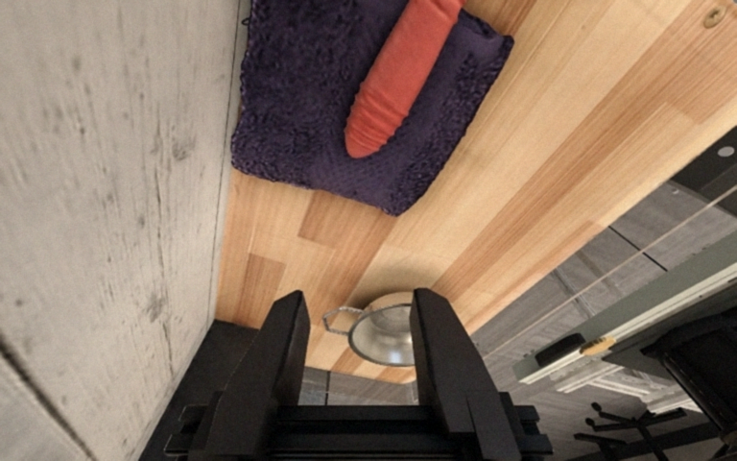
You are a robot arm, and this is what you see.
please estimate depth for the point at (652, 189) 6.5in.
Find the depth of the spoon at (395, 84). 4.2in.
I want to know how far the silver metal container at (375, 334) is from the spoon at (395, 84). 8.5in.
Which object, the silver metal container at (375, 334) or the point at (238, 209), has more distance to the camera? The silver metal container at (375, 334).
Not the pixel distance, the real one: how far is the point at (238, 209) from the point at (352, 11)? 5.2in.
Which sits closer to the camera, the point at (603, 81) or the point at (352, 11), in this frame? The point at (352, 11).
